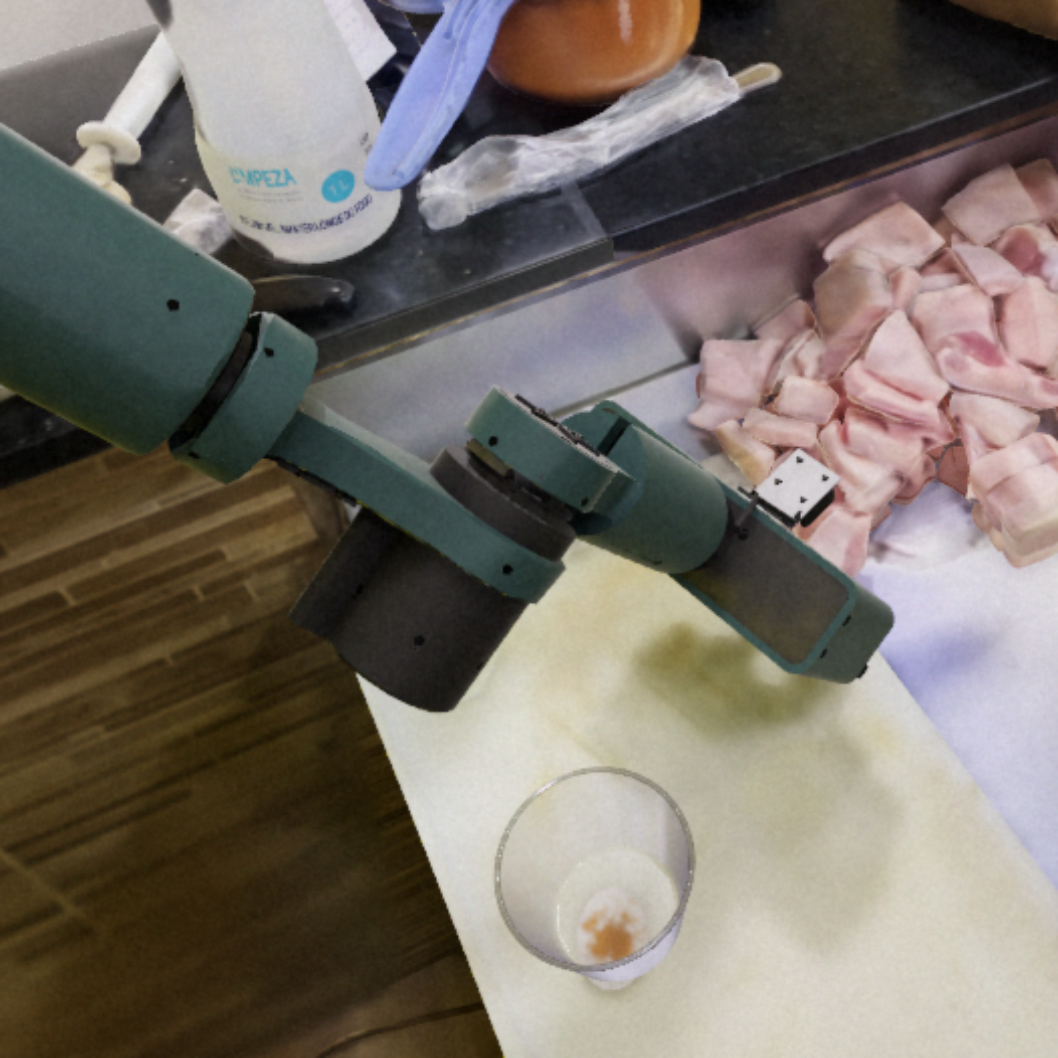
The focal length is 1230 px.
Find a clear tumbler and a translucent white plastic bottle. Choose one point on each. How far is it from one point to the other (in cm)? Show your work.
Clear tumbler: at (632, 851), depth ≈ 61.1 cm
Translucent white plastic bottle: at (268, 99), depth ≈ 56.2 cm
Difference across the image ≈ 39.6 cm
Depth difference = 61.1 - 56.2 = 4.9 cm
Distance = sqrt(difference across the image^2 + depth difference^2) = sqrt(39.6^2 + 4.9^2) = 39.9 cm
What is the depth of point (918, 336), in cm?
73.7
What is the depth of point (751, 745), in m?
0.65
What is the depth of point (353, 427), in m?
0.39
